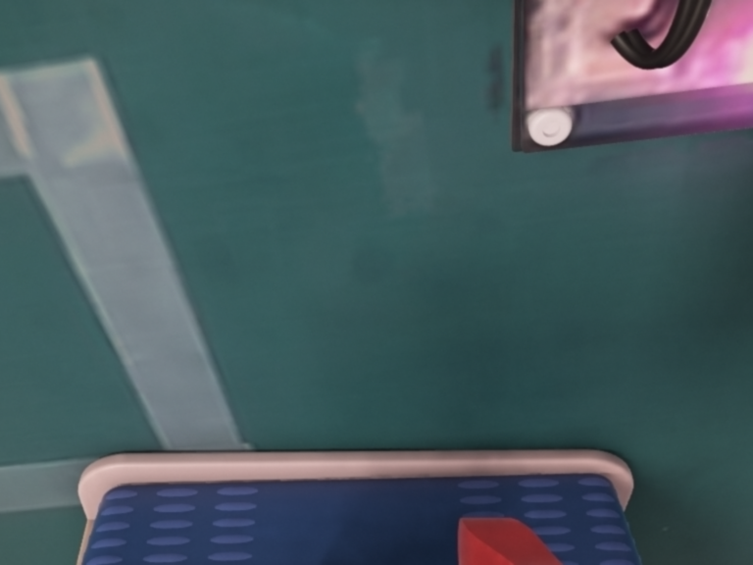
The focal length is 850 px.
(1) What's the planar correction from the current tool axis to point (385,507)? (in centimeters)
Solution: To line the gripper up with point (385,507) in its own frame, it should move 0.5 cm to the right and 3.6 cm down.
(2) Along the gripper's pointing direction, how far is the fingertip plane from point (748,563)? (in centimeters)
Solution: It's 9.3 cm.
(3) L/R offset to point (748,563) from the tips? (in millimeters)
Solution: 111 mm to the right to line up with point (748,563).
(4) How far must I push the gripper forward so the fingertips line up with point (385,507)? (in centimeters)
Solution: It's 5.7 cm.
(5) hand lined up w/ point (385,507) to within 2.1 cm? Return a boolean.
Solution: false
